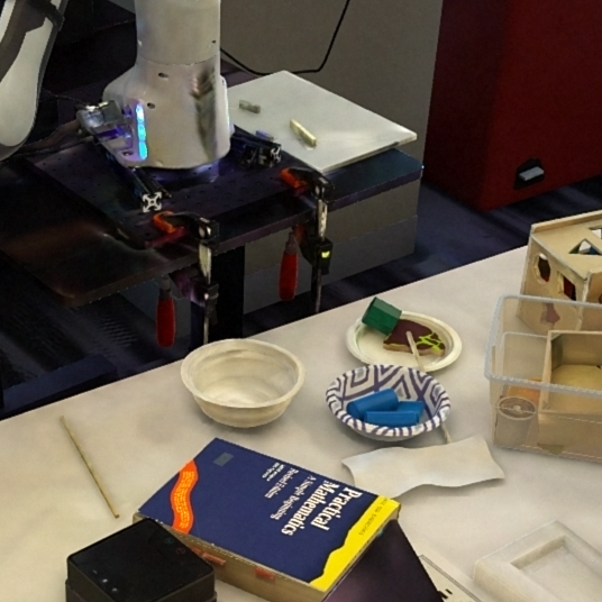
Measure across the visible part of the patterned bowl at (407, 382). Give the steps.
Actual span ≈ 15.1 cm
Edges: (326, 403), (450, 403)
Span in pixels = 450 - 326 = 124 px
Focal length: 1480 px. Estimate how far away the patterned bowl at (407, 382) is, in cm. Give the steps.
Distance = focal length × actual span / span in pixels = 1480 × 15.1 / 124 = 180.2 cm
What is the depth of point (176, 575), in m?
1.539
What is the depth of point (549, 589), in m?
1.583
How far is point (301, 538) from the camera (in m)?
1.617
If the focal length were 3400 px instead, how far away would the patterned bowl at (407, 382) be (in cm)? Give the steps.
Distance = focal length × actual span / span in pixels = 3400 × 15.1 / 124 = 414.0 cm
